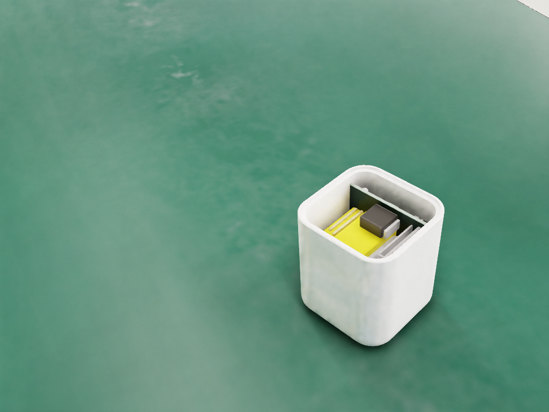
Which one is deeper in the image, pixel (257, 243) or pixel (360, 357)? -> Pixel (257, 243)
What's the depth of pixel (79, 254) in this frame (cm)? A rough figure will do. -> 25 centimeters
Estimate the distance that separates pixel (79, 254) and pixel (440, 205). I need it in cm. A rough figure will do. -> 13 centimeters
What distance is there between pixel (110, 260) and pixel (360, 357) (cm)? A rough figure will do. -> 10 centimeters
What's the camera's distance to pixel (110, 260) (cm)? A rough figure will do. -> 25 centimeters
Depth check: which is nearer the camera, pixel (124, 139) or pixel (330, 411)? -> Pixel (330, 411)
